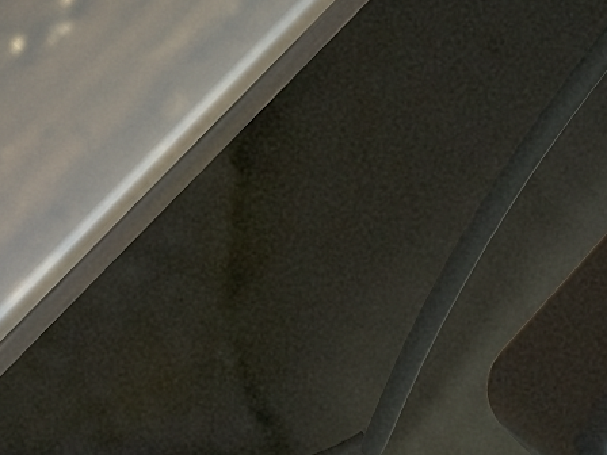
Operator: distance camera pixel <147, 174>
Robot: Pixel <147, 174> sits about 1.9 feet away.
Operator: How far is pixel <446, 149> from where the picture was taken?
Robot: Somewhere near 4.7 feet.
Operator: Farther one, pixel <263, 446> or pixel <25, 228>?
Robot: Looks like pixel <263, 446>.
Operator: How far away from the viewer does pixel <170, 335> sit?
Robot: Roughly 4.7 feet from the viewpoint.
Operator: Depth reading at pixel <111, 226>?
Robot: It's about 1.9 feet away.
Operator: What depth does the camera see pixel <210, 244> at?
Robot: Somewhere near 4.7 feet.
